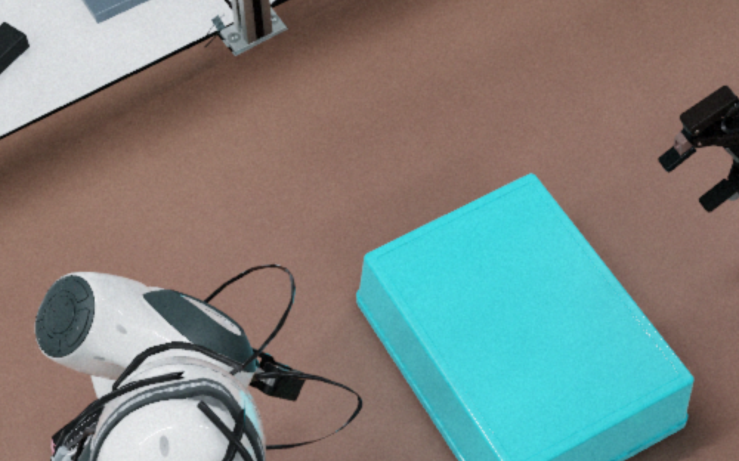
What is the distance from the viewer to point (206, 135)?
1799 mm

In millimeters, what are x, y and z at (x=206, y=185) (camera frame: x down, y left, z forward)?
(-57, 206, 1757)

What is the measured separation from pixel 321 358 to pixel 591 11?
24.89 inches

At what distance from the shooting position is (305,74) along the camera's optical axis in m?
1.850

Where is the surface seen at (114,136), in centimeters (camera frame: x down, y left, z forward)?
(-12.2, 33.1, 179.8)

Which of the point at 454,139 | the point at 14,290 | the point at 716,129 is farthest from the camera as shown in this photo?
the point at 454,139

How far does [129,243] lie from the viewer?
67.43 inches

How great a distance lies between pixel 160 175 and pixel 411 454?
487 millimetres

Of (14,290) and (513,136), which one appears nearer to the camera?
(14,290)

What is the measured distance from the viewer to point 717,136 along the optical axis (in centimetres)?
148.7

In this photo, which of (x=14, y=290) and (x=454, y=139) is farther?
(x=454, y=139)

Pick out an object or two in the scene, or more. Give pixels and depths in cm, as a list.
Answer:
- cyan plastic bin (516, 352): 151.7 cm

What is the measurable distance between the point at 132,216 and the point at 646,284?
62.9 cm

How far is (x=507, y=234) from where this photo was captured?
1.595 metres

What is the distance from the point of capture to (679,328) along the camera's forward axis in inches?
64.98

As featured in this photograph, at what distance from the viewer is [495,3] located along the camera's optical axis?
6.274 feet

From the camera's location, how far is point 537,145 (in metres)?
1.788

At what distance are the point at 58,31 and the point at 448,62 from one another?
540 millimetres
